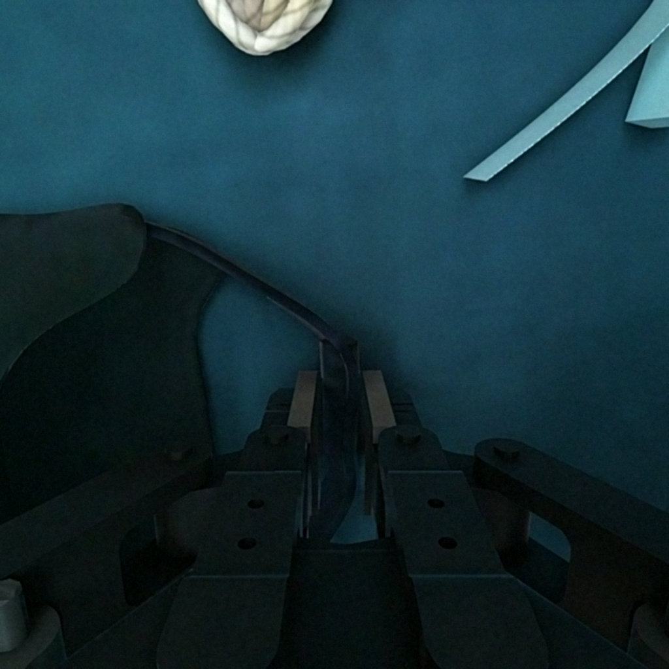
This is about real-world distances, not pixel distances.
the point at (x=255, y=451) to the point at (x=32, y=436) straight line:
3 inches.
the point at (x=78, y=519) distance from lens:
3 inches.
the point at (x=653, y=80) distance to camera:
5 inches.
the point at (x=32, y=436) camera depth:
6 inches.
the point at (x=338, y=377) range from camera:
6 inches.
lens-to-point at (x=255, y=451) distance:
4 inches.
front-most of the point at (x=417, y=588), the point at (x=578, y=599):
The point at (x=417, y=588).
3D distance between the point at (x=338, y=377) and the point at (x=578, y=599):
3 inches.
